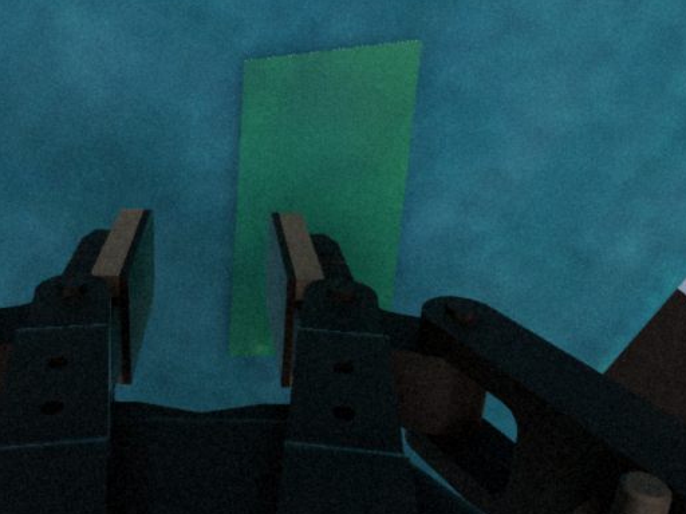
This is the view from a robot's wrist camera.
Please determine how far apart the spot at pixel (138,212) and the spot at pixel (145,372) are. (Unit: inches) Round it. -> ~3 in
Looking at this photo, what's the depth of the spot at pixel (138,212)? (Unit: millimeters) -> Approximately 146 mm.
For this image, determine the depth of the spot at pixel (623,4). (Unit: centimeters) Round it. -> Estimated at 19 cm.
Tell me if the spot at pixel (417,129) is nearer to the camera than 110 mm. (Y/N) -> N
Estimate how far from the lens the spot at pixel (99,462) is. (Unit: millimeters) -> 64 mm from the camera.
